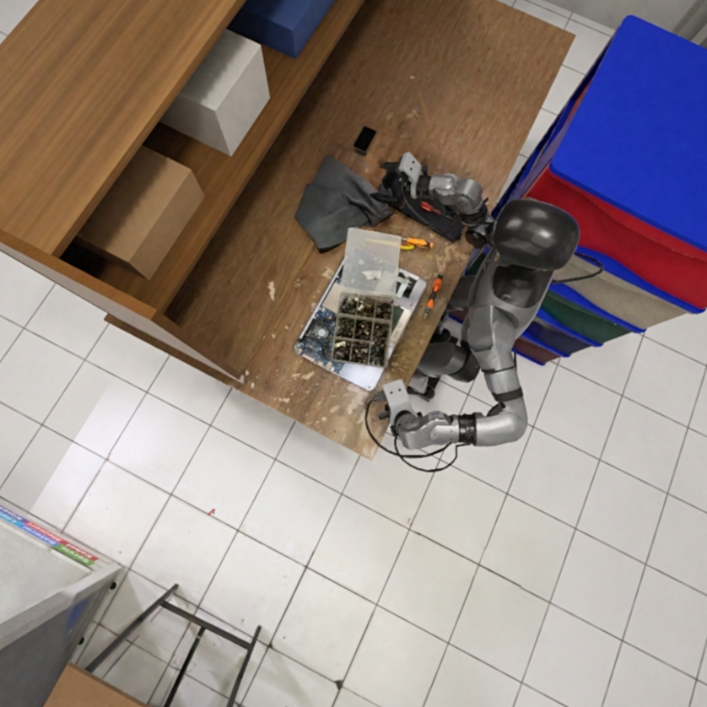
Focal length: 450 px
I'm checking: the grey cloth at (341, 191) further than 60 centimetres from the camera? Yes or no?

Yes.

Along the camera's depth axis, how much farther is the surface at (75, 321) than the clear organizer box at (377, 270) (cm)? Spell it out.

Seventy-four centimetres.

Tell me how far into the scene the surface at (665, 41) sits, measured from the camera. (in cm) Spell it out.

One hundred one centimetres.

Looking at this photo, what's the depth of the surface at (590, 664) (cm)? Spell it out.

One hundred seventy-nine centimetres.

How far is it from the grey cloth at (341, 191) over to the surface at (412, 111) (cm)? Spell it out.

Thirty-eight centimetres.

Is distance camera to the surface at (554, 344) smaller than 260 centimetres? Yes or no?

Yes.

